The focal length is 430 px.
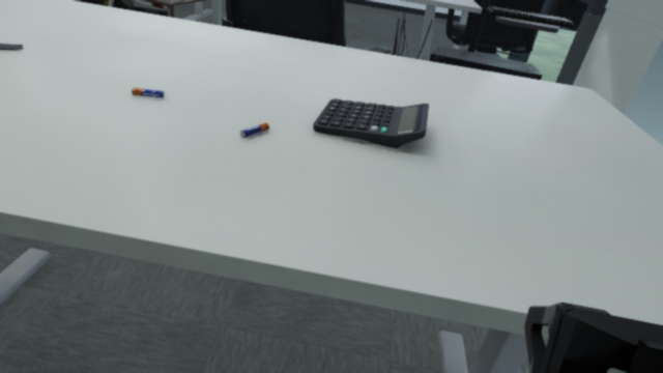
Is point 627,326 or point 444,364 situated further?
point 444,364

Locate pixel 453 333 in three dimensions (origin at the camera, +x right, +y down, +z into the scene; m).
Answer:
(0.372, 0.448, 1.324)

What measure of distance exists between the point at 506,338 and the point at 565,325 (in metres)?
0.77

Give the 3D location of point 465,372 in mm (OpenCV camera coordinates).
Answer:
(374, 519, 1208)

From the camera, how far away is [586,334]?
0.556ft

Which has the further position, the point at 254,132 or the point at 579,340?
the point at 254,132

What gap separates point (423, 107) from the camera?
65.0 centimetres

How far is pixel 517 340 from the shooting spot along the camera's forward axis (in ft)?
2.80

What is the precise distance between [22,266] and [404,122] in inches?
51.26

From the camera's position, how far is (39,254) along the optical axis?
136.8 cm

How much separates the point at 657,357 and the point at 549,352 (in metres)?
0.04

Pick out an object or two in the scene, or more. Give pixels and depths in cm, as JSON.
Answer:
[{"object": "dark grey calculator", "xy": [398, 125], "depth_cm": 60.5}]

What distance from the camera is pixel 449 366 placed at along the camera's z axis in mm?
1218

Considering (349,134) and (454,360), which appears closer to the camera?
(349,134)

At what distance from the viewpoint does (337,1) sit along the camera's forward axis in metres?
1.29

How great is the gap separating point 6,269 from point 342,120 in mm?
1251

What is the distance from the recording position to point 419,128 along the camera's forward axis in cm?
57.6

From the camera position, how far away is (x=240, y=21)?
1507mm
